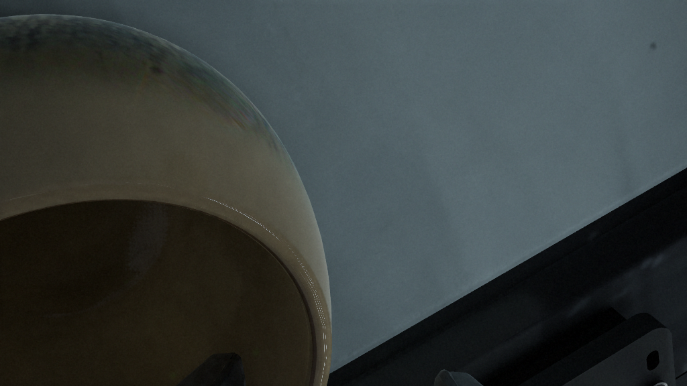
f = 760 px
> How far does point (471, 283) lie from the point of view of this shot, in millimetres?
275 mm
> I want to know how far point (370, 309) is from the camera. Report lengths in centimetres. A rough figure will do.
26 cm
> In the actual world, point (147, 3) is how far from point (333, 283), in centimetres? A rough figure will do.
11 cm
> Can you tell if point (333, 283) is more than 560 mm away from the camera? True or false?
False
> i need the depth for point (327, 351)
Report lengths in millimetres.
137 mm
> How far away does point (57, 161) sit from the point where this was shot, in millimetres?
106 mm
